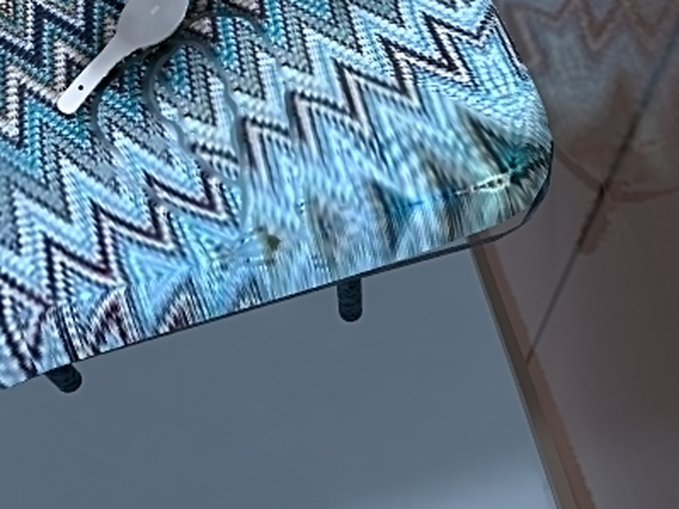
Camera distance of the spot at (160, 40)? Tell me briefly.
The spot at (160, 40) sits 30.5 inches from the camera.
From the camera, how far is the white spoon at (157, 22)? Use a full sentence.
The white spoon at (157, 22) has a depth from the camera of 31.0 inches.
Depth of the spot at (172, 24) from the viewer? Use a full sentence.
Measured from the camera, the spot at (172, 24) is 30.8 inches away.
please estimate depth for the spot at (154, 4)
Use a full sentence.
The image puts the spot at (154, 4) at a depth of 31.1 inches.
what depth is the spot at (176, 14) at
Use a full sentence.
The distance between the lens and the spot at (176, 14) is 31.0 inches.
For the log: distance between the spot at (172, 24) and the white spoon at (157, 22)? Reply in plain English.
Straight-line distance, the spot at (172, 24) to the white spoon at (157, 22): 0.5 inches.
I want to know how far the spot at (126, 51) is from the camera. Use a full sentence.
As far as I can tell, the spot at (126, 51) is 30.2 inches from the camera.
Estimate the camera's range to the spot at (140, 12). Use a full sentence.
The estimated depth of the spot at (140, 12) from the camera is 31.1 inches.
